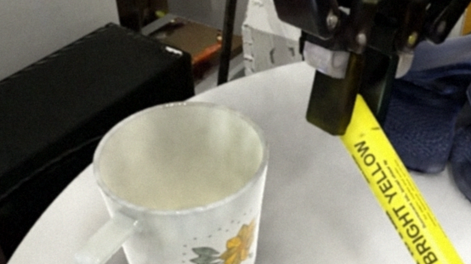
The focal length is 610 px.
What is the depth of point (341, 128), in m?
0.26
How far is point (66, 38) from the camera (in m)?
1.17
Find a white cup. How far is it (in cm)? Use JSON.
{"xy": [201, 190], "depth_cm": 40.1}
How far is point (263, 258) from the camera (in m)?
0.39
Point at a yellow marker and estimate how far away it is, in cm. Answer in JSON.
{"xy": [396, 182], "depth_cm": 24.8}
